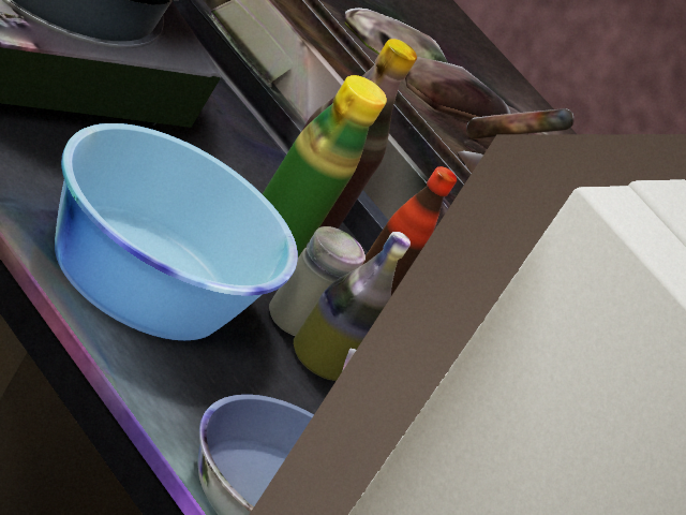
Query: camera to the spot at 464,245 distance pls
A rough figure will do. Tell me briefly.
Result: About 5 ft.
Query: Report the depth value at the spot at 47,297. A rough figure will do. Tell me briefly.
Result: Close to 9 ft.
Query: Compared with the light blue plastic basin near 233,259, is the spot at 533,93 farther from the camera? Return a boolean.
Result: True
Query: Relative to the camera, is the spot at 409,321 nearer than the spot at 245,346? Return a boolean.
Result: True
